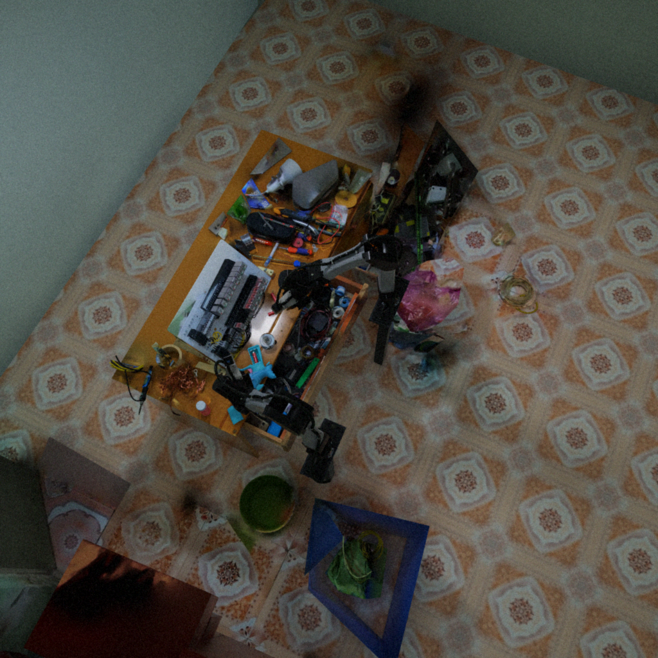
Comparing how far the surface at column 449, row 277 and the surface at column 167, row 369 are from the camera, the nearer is the surface at column 167, row 369.
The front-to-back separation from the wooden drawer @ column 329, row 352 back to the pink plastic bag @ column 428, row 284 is 1.6 feet.
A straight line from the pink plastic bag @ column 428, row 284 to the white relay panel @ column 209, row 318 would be 3.6 feet long.
